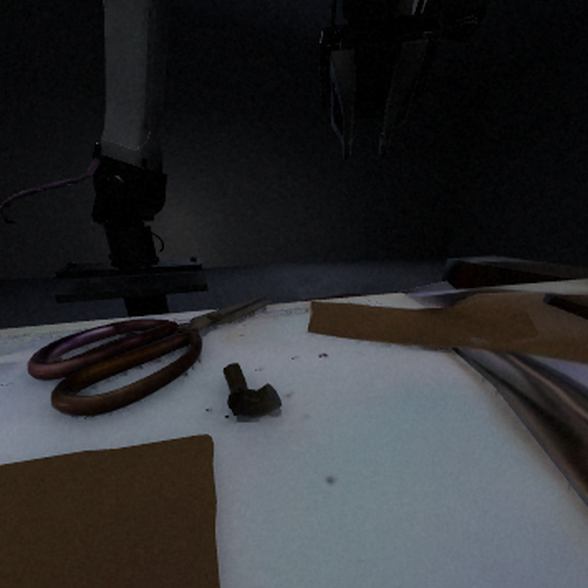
camera to point column 469, row 0 distance pls
Measure in millimeters. Just the number.
293
Which one is deeper in the image, the dark bent cylinder at pixel column 260, row 404 or the dark red handled scissors at pixel column 166, row 342?
dark red handled scissors
Between the brown strip at pixel column 419, row 322 and point column 130, row 360, what's closest to the camera?
point column 130, row 360
Quick one: how much further out is point column 448, row 330 than point column 443, row 484? Measure in millimeters. Just the number.
138
How far from the brown strip at pixel column 419, row 322 is the dark bent cylinder at pixel column 260, row 404? Measure in millimeters. Just the number.
199
Who's closer to the camera, point column 138, row 221 or point column 371, row 474?
point column 371, row 474
Depth reading at point column 287, row 464? Measure in millimeters. Just the number.
102
Could you work out the distance between point column 443, row 484 and the dark red handled scissors at pixel column 166, row 342? Measure in millimeters. Just the number.
195
